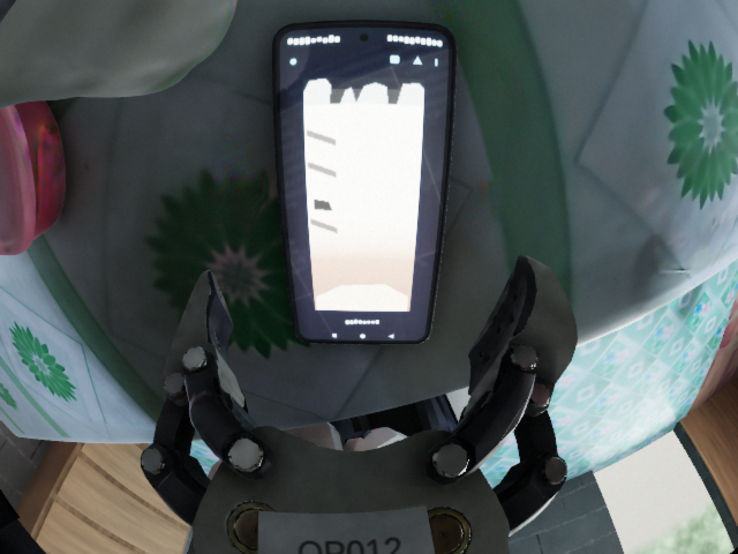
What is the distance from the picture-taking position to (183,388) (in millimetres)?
79

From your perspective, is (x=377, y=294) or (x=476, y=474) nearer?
(x=476, y=474)

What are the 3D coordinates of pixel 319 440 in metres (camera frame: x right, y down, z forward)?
(-0.048, 0.161, 0.290)

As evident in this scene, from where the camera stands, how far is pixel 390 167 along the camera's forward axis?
13.3 cm

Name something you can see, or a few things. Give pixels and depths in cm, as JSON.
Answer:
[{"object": "black smartphone", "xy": [368, 271], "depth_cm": 15.7}, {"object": "pink plastic food container", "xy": [54, 176], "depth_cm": 12.3}]

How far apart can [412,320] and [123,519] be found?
6.438ft

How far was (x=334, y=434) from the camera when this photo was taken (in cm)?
30.7

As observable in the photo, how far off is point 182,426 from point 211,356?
2.5 centimetres

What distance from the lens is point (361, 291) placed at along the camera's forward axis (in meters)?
0.162

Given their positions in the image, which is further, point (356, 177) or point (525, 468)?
point (356, 177)

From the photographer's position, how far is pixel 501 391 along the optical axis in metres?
0.068

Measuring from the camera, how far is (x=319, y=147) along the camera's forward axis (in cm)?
12.8

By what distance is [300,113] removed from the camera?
12.1cm

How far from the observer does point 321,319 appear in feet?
0.560

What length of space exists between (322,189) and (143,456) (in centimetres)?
12.1

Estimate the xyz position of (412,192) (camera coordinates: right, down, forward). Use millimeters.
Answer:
(19, -37, 138)

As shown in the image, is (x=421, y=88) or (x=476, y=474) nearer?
(x=476, y=474)

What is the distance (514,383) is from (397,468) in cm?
3.3
